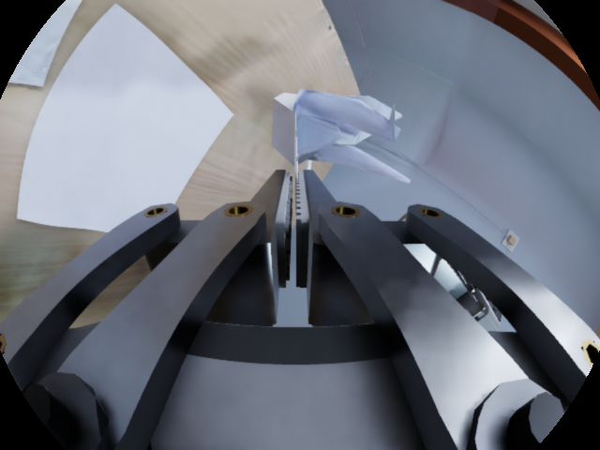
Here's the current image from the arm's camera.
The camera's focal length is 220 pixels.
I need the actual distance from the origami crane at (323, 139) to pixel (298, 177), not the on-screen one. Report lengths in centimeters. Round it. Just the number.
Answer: 4
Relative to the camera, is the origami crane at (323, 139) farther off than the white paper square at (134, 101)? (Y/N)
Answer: N
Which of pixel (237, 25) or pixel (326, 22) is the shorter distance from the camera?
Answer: pixel (237, 25)
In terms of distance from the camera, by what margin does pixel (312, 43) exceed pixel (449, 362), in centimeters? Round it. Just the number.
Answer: 26
